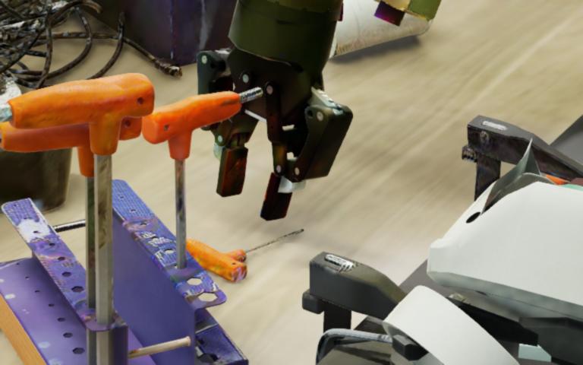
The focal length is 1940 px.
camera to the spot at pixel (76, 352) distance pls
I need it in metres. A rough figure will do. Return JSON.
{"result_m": 1.3}

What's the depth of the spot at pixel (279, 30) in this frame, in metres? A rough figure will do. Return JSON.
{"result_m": 1.4}

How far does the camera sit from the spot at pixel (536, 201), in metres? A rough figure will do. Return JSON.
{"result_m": 0.9}

